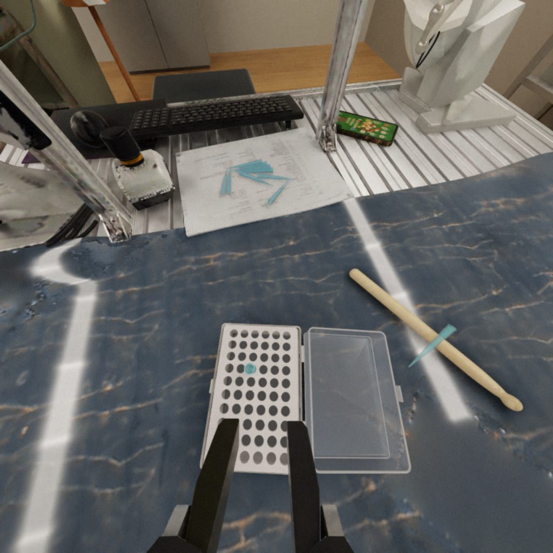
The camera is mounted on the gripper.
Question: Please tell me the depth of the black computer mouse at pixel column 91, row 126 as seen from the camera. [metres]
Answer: approximately 0.380m

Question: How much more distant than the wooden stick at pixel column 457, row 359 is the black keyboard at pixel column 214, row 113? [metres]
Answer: approximately 0.197m

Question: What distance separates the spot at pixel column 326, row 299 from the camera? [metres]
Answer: approximately 0.274m

